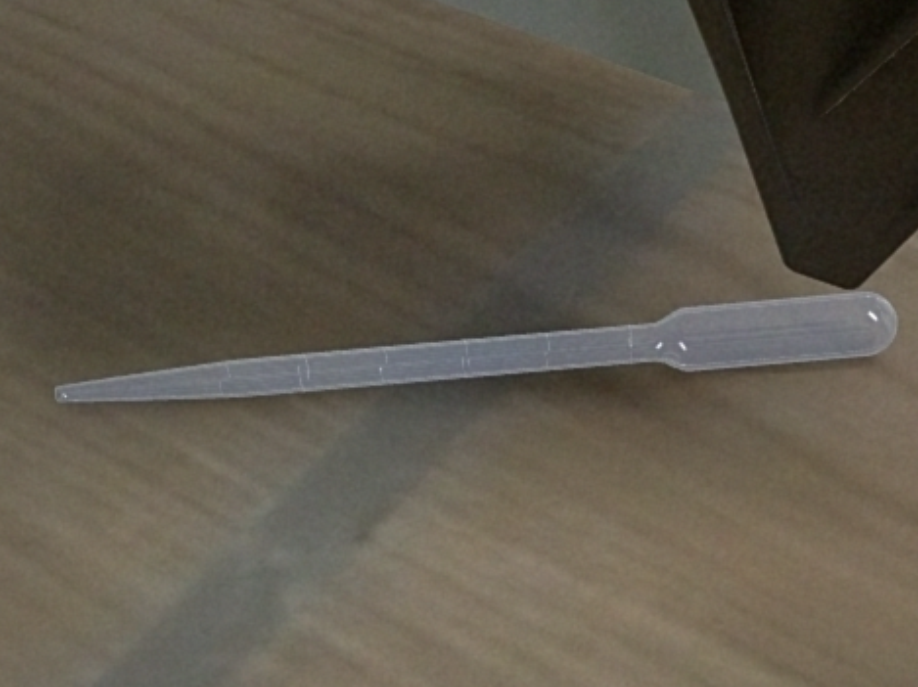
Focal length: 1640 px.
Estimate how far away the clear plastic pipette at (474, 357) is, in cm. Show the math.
Physical span ≈ 15.4 cm
Edge pixels: (54, 394), (896, 321)
Span in the image = √((896 − 54)² + (394 − 321)²) = 845 px
Distance from the camera = focal length × physical span ÷ span in the image = 1640 × 15.4 ÷ 845 = 29.9 cm
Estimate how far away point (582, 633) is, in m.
0.26
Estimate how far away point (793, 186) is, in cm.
22.6
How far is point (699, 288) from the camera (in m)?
0.31
